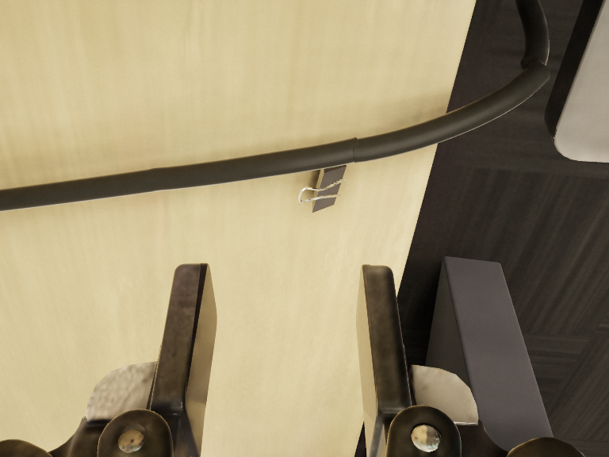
Give me the depth of the black cable located at (410,139). I need it in mm. Leave out the unit. 194
Give me the depth of point (499,303). I need it in mm. Leave out the unit. 1288
Give me the depth of the binder clip located at (327,188). I need it in mm. Leave out the unit. 220
Give me the depth of point (600,354). I need it in mm. Leave out the unit. 1607
